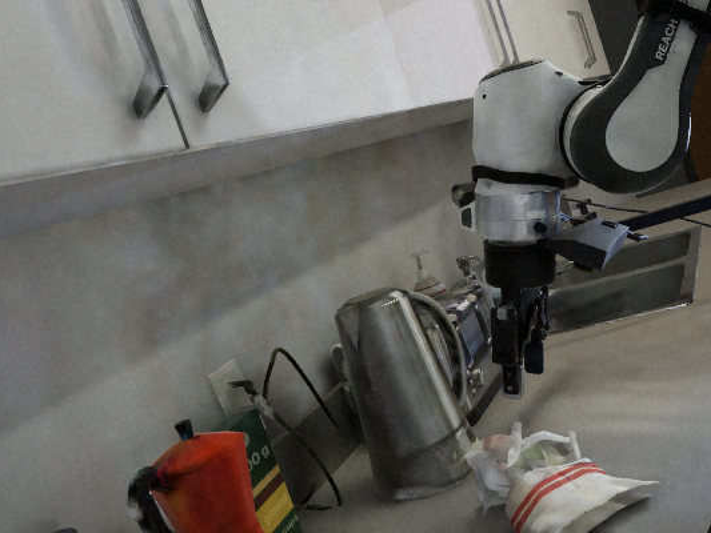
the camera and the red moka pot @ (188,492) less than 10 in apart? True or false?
False
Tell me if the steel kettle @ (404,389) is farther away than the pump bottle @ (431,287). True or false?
False
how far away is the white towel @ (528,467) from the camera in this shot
Maybe 38.5 in.
